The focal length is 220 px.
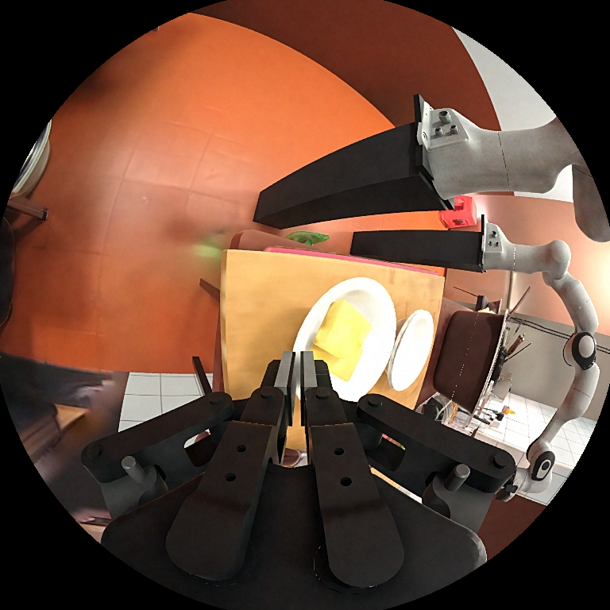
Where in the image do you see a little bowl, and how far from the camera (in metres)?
(402, 379), 0.230 metres

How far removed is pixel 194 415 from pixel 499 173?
1.443 feet

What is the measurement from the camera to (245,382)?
14.8 centimetres

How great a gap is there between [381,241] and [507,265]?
2.085 ft

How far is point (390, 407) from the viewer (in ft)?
0.209

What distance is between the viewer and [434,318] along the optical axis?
33.2 cm

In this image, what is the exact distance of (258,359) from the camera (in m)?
0.151

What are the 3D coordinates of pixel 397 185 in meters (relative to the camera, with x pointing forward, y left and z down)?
(0.338, -0.173, -0.224)

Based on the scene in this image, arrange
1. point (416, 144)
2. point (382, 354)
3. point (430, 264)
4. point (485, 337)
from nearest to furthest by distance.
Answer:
point (382, 354) < point (416, 144) < point (485, 337) < point (430, 264)

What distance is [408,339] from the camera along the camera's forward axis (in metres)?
0.254

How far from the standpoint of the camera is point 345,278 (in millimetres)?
185

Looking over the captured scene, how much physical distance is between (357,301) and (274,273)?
0.206 ft

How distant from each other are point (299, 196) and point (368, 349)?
0.534 m

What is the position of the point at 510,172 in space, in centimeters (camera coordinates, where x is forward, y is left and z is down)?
(17.9, -31.5, -20.3)

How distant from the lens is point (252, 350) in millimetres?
147

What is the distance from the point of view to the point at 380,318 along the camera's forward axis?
6.29 inches

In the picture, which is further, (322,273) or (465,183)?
(465,183)

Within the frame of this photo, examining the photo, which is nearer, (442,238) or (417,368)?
(417,368)

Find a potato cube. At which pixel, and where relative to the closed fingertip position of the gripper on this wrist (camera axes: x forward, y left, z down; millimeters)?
[341,317], offset (16, -25, -29)
